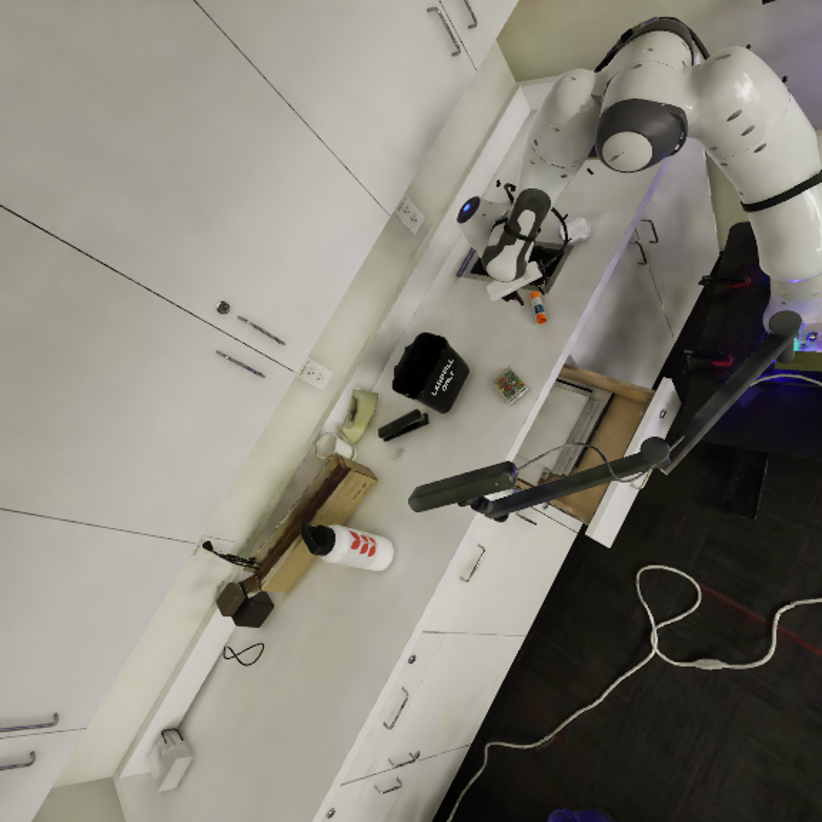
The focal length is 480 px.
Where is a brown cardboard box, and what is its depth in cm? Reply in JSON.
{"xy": [337, 481], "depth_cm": 143.6}
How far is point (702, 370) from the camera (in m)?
1.137
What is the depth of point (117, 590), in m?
0.956
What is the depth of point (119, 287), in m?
0.801
